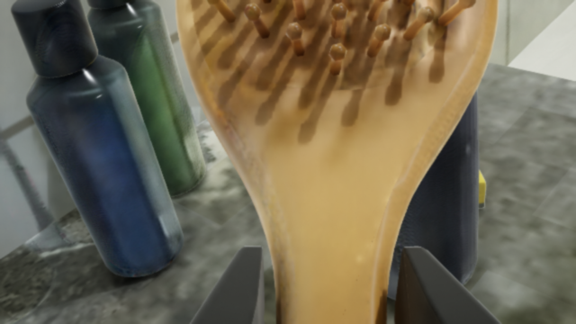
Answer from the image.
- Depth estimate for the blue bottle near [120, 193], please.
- 344 mm.
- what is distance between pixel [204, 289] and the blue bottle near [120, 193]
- 68 mm.
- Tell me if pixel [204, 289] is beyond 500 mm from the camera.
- Nope.
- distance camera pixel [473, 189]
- 307 mm.
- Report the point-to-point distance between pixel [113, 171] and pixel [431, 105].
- 254 mm.
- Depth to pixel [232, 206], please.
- 418 mm.
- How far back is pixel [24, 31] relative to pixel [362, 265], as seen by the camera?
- 205 mm.
